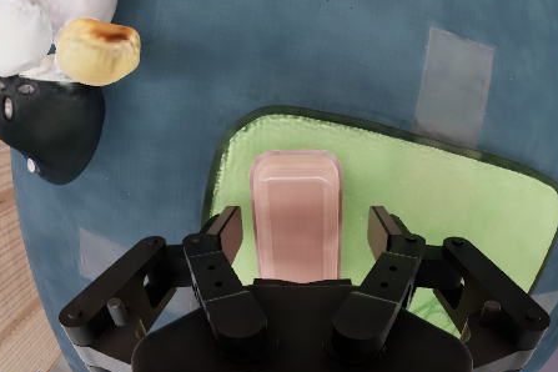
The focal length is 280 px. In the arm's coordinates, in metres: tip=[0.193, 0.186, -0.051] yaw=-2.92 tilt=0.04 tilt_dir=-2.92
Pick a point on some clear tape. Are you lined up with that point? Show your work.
Clear tape: pixel (451, 84)
Going straight down, the gripper lands at: (304, 212)
Offset right in the picture ~ 0.093 m
Offset up in the picture ~ 0.077 m
Picture right, in the arm's axes = (cos(yaw), sin(yaw)) = (cos(-2.92), sin(-2.92)) = (-0.976, -0.220)
Picture up, in the arm's axes = (-sin(yaw), cos(yaw)) = (0.220, -0.976)
Move = offset right * picture right + offset up * picture up = 0.093 * (-0.976, -0.220) + 0.077 * (0.220, -0.976) = (-0.074, -0.096) m
Target = tip + move = (0.193, 0.186) + (-0.074, -0.096) = (0.119, 0.090) m
Length of the move = sqrt((-0.074)**2 + (-0.096)**2) = 0.121 m
Lined up (within 0.02 m)? 0.121 >= 0.02, so no
